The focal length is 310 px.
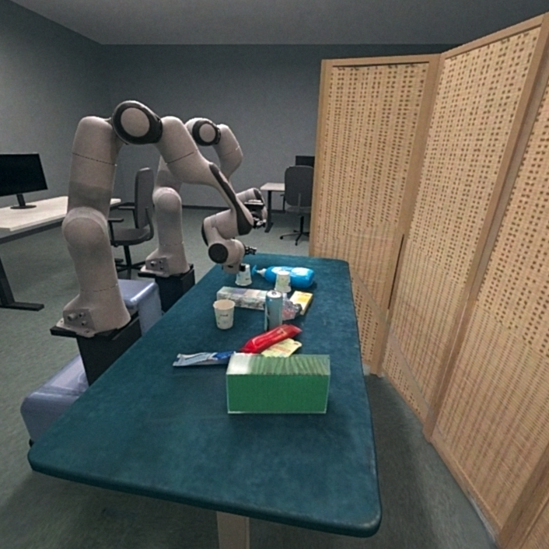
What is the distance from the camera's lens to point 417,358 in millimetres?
1594

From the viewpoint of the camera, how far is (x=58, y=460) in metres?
0.610

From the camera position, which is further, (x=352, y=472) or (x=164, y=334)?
(x=164, y=334)

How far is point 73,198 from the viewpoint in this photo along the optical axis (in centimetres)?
91.0

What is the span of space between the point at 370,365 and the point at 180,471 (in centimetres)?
162.1

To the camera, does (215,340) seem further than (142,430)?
Yes

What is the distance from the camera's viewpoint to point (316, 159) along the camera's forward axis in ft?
5.302

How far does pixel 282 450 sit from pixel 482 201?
3.668ft

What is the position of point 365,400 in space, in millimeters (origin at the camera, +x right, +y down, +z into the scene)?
(230, 318, 771)

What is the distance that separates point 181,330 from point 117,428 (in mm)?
400

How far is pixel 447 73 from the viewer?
127.8 centimetres

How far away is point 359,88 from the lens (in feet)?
4.830

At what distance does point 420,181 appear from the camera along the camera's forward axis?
1479 millimetres

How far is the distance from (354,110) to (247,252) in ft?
2.944

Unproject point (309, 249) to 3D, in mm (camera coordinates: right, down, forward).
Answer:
(207, -146, 1801)

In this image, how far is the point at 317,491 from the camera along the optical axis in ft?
1.847

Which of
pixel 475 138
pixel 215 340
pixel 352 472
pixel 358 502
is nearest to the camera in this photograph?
pixel 358 502
